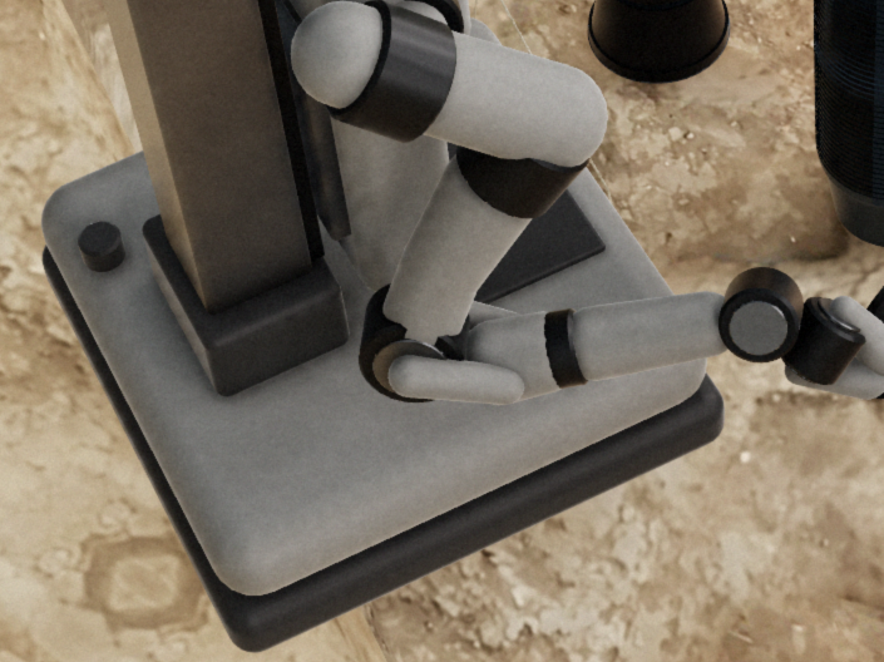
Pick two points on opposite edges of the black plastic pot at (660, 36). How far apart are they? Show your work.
True size ≈ 14.4 cm
Opposite edges: (588, 32), (729, 21)
Apparent size = √((729 - 588)² + (32 - 21)²) = 141 px
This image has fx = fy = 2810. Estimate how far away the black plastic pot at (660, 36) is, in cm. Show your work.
Distance = focal length · true size / apparent size = 2810 · 14.4 / 141 = 287.0 cm
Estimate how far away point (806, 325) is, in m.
2.26
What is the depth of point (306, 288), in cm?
240.8
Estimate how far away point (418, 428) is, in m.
2.41
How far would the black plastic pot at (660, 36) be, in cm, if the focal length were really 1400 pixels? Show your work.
Distance = focal length · true size / apparent size = 1400 · 14.4 / 141 = 143.0 cm
